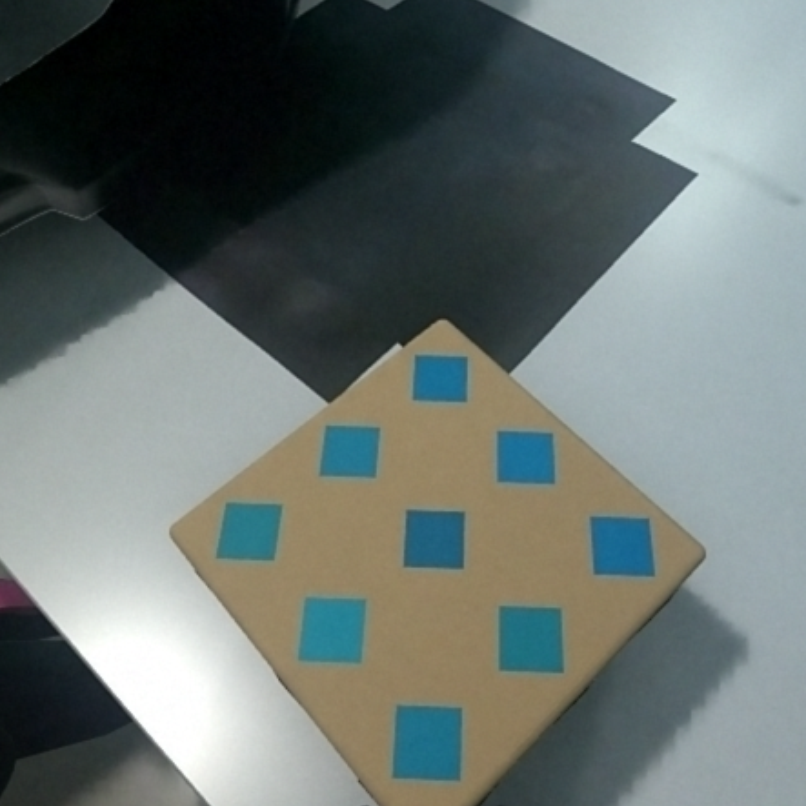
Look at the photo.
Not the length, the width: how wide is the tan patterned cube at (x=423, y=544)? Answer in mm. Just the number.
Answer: 57
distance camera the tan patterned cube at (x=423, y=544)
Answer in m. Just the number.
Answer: 0.105
